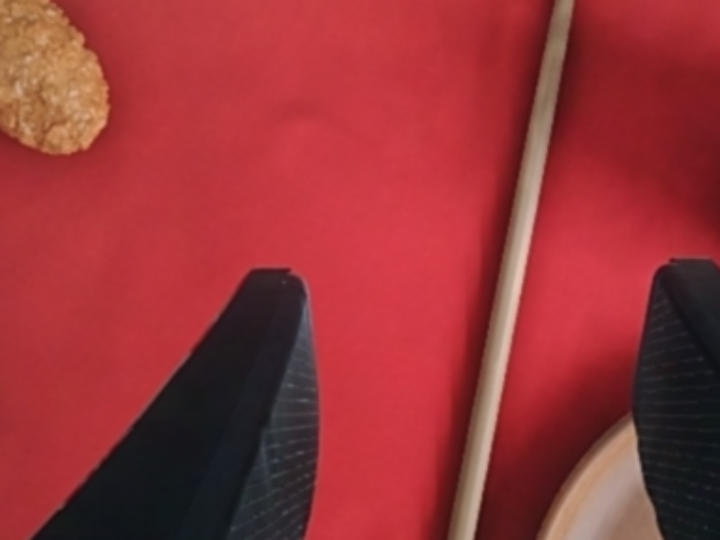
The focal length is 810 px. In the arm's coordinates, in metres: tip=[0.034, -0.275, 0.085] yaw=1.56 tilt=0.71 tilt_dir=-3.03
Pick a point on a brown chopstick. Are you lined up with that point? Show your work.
Brown chopstick: pixel (520, 250)
Where the gripper would land, going straight down: (506, 307)
Error right in the picture ≈ 0.004 m
Error up in the picture ≈ 0.016 m
Picture right, in the arm's axes = (cos(yaw), sin(yaw)) = (cos(1.56), sin(1.56)) = (0.011, 1.000)
Picture up, in the arm's axes = (-sin(yaw), cos(yaw)) = (-1.000, 0.011)
Move = error right · picture right + error up · picture up = 0.004 · (0.011, 1.000) + 0.016 · (-1.000, 0.011) = (-0.016, 0.004) m
New position = tip + move = (0.034, -0.275) + (-0.016, 0.004) = (0.018, -0.271) m
Length of the move = √((-0.016)² + 0.004²) = 0.016 m
Lined up (within 0.02 m)? 0.016 < 0.02, so yes
